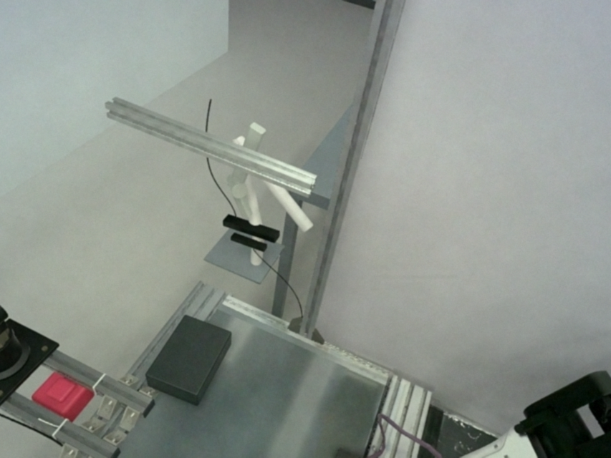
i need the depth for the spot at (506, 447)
About 58.4 centimetres.
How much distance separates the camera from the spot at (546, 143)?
About 57.3 centimetres.
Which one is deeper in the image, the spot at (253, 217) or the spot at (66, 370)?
The spot at (253, 217).
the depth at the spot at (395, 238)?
About 75.0 centimetres.
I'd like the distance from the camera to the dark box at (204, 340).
About 90.9 centimetres.
